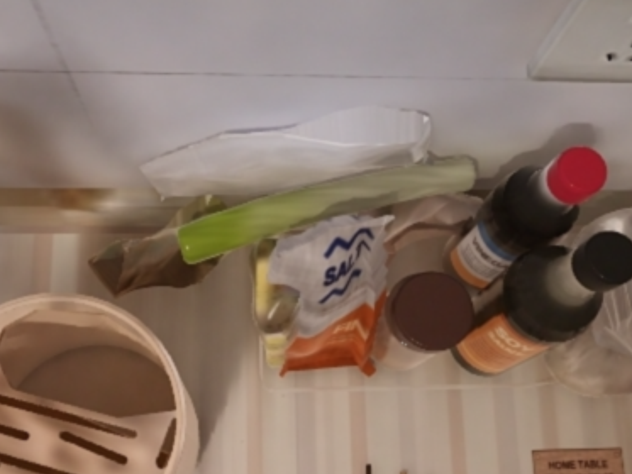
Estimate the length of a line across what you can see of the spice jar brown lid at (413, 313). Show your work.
Physical span ≈ 6.1 cm
Edge pixels: (398, 282), (434, 355)
Span in the image = √((434 - 398)² + (355 - 282)²) = 81 px
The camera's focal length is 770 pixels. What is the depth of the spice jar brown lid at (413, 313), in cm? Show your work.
Distance = focal length · physical span / span in the image = 770 · 6.1 / 81 = 58.0 cm
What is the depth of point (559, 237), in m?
0.54
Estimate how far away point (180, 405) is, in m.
0.45
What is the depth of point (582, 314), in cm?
49.2
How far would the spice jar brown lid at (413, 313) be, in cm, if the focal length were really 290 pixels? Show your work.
Distance = focal length · physical span / span in the image = 290 · 6.1 / 81 = 21.8 cm
